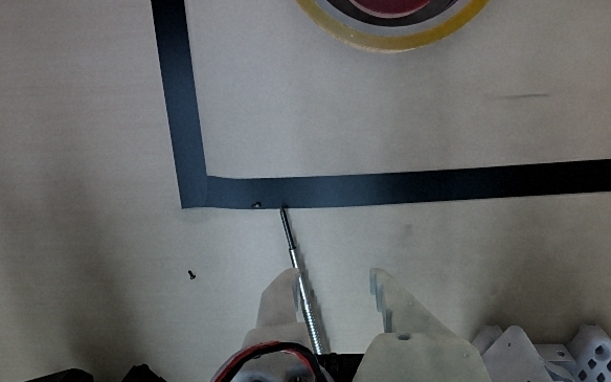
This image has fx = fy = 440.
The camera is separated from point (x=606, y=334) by 0.232 meters.
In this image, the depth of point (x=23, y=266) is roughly 0.273 meters.
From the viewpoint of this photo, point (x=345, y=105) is 0.224 meters away.
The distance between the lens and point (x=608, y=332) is 0.241 meters.
